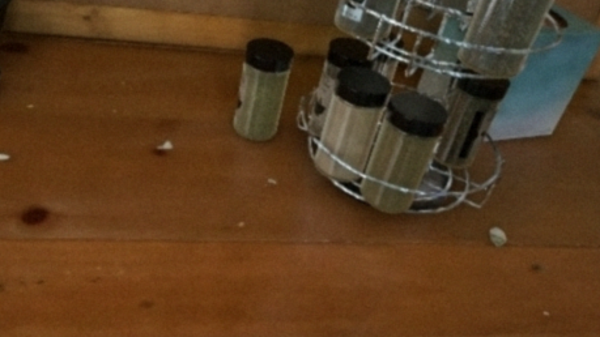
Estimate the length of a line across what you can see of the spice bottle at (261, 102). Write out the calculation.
Real span ~ 4.3 cm
Endpoints: (237, 97), (282, 107)
Span in pixels = sqrt((282 - 237)**2 + (107 - 97)**2) = 46 px
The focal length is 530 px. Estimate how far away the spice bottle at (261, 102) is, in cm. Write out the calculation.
Depth = focal length * real span / span in pixels = 530 * 4.3 / 46 = 49.5 cm
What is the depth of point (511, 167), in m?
0.539
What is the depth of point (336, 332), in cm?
34.9
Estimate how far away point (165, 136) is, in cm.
49.8
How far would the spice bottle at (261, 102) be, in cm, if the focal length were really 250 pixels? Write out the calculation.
Depth = focal length * real span / span in pixels = 250 * 4.3 / 46 = 23.4 cm
